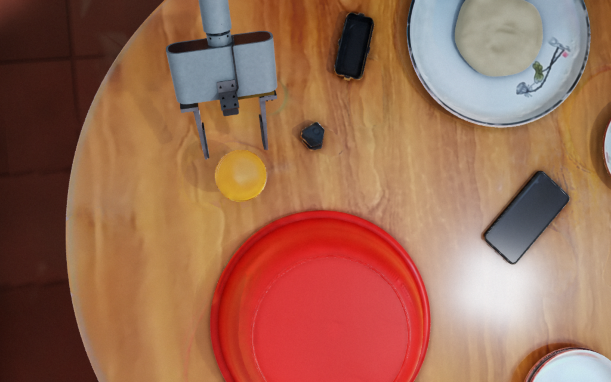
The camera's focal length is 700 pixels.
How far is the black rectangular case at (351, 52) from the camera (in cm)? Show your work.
Physical size ≈ 12.3 cm
Edges: (345, 79), (362, 13)
Size in the image = √((362 - 345)² + (79 - 13)²) = 68 px
Distance from the camera = focal length · physical size / size in the image = 700 · 12.3 / 68 = 126.6 cm
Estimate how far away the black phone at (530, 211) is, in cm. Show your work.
Physical size ≈ 16.8 cm
Edges: (496, 251), (555, 182)
Size in the image = √((555 - 496)² + (251 - 182)²) = 91 px
Distance from the camera = focal length · physical size / size in the image = 700 · 16.8 / 91 = 129.2 cm
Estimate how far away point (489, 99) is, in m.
1.278
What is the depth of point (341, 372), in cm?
112.7
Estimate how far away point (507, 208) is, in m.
1.279
